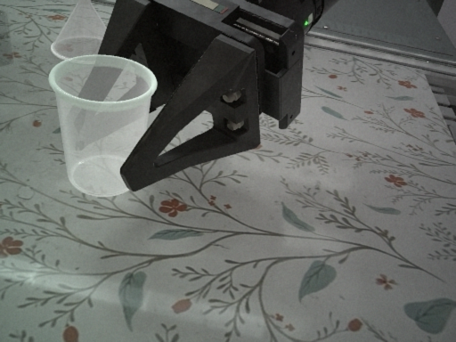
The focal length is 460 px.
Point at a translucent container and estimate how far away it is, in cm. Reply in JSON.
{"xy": [89, 110], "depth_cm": 18.4}
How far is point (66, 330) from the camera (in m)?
0.198
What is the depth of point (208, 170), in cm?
30.5
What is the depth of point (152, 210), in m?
0.266
